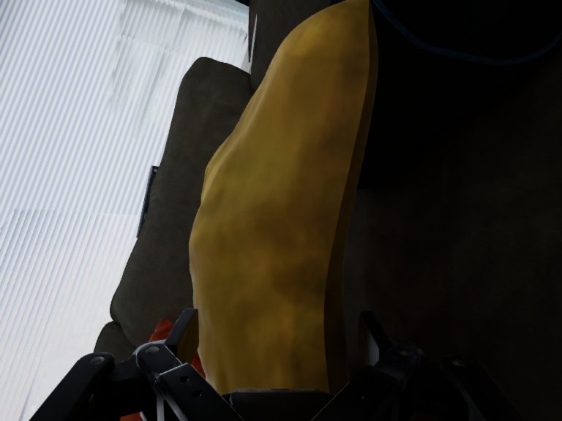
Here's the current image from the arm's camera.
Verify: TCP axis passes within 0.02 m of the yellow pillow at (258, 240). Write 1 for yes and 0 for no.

0

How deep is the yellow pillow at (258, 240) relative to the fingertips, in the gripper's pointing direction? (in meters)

0.011 m

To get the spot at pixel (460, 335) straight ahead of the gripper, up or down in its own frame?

down

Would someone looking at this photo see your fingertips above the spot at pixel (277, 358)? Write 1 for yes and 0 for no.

1

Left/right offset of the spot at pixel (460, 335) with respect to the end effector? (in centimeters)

right by 12.4 cm

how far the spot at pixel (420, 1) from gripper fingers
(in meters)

0.203 m

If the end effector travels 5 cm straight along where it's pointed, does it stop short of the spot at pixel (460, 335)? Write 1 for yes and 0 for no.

0

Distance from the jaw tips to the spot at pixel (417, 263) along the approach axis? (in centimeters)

12.3 cm

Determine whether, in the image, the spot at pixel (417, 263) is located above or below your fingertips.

above

